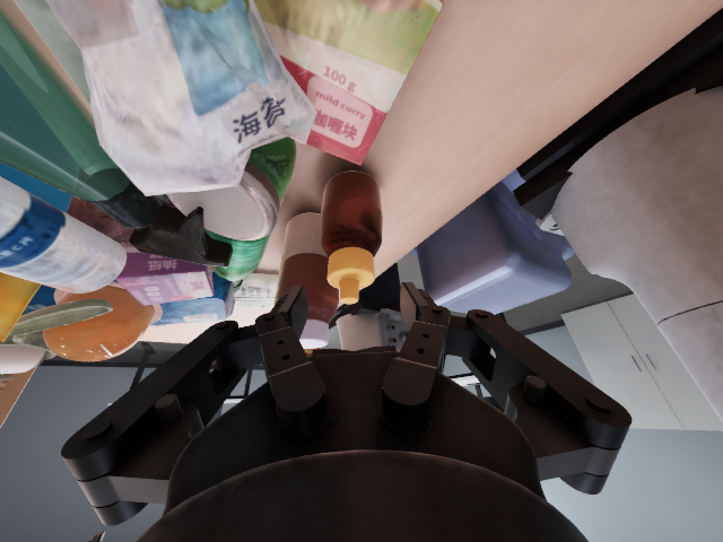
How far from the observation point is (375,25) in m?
0.12

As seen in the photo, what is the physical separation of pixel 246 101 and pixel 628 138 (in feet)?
0.91

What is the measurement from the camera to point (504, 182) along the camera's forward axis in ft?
1.40

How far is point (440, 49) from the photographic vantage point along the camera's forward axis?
156 mm

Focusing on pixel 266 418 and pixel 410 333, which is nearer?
pixel 266 418

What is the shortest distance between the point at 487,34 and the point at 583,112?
11.4cm

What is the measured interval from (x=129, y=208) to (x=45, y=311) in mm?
107

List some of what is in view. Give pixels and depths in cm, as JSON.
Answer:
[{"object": "white snack bag", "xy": [168, 125], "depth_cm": 10.9}, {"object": "white bottle", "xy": [52, 243], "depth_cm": 14.3}, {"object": "purple small box", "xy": [157, 287], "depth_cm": 21.6}, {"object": "dark bottle", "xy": [355, 215], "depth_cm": 20.0}]

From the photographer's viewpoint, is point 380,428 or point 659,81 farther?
point 659,81

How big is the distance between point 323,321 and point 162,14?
0.674 feet

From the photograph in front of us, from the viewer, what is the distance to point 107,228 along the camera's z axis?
0.714ft

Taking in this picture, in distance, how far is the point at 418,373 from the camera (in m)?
0.06

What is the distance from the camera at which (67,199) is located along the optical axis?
18.3 centimetres

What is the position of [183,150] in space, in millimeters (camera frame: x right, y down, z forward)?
(-88, -60, 118)

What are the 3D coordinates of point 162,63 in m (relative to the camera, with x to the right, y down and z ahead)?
(-0.079, -0.083, 0.094)

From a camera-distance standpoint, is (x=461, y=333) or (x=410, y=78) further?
(x=410, y=78)

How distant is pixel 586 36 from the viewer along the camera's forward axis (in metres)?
0.15

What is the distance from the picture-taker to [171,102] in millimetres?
103
